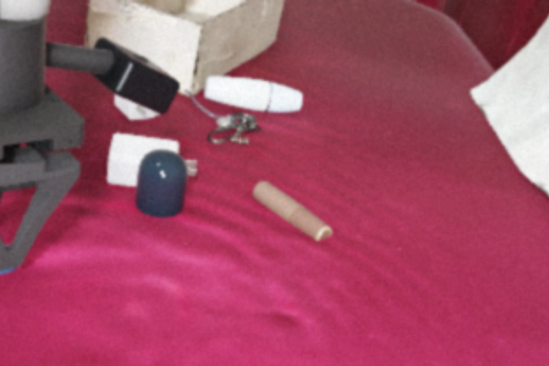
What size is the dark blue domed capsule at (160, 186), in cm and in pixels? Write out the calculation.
Physical size: about 4.8 cm
Endpoints: (157, 217), (165, 149)
Apparent size = sqrt((165 - 157)^2 + (217 - 149)^2) = 68 px
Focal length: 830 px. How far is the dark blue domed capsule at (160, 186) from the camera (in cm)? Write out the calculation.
Distance from the camera = focal length * physical size / apparent size = 830 * 4.8 / 68 = 58.6 cm
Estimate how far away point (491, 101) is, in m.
0.87
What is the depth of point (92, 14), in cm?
77.6
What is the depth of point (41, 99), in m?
0.45
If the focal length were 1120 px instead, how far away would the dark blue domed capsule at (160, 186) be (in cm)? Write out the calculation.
Distance from the camera = focal length * physical size / apparent size = 1120 * 4.8 / 68 = 79.1 cm
